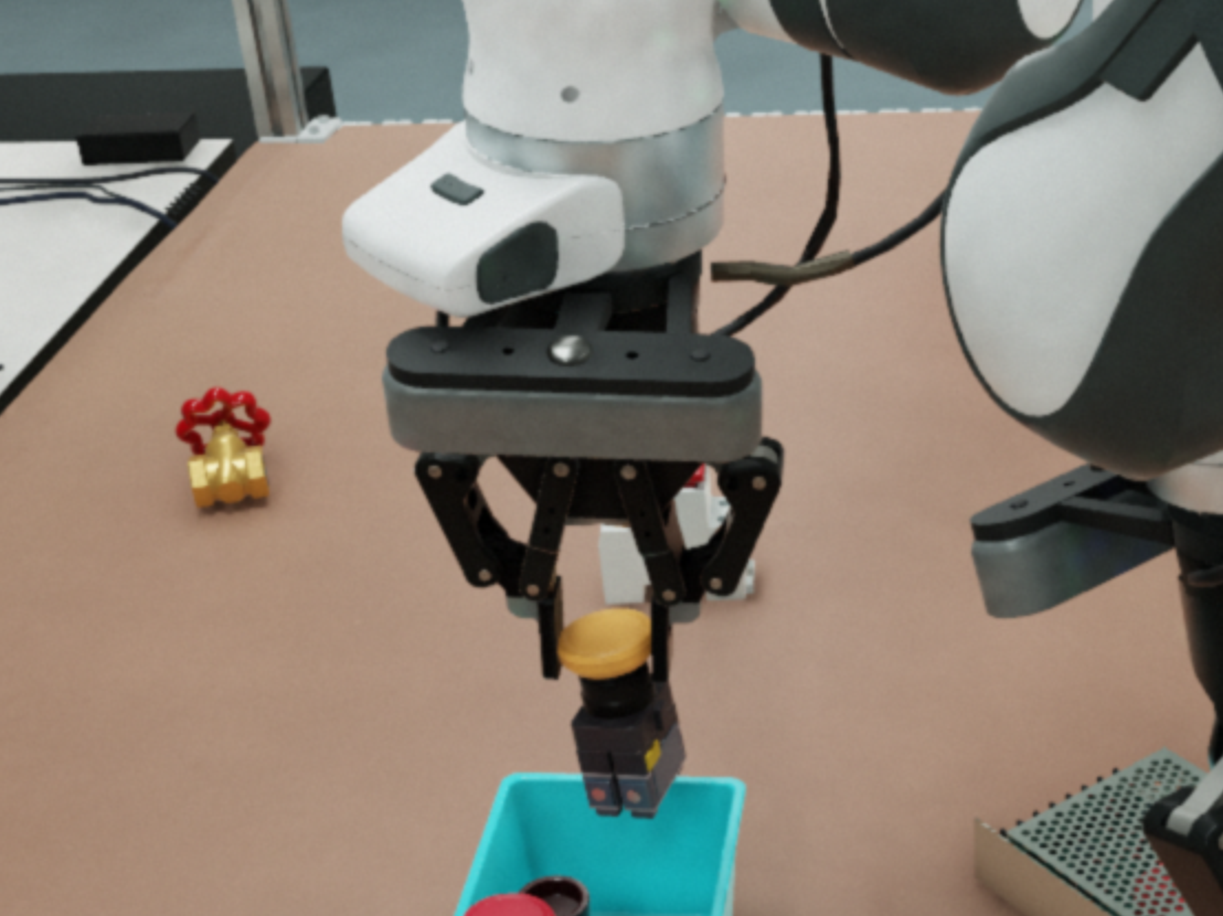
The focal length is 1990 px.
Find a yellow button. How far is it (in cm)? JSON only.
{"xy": [610, 742], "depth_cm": 79.3}
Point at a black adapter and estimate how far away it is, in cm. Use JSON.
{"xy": [120, 146], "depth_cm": 188.8}
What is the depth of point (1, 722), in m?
1.078
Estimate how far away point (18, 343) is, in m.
1.548
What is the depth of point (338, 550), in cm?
121.7
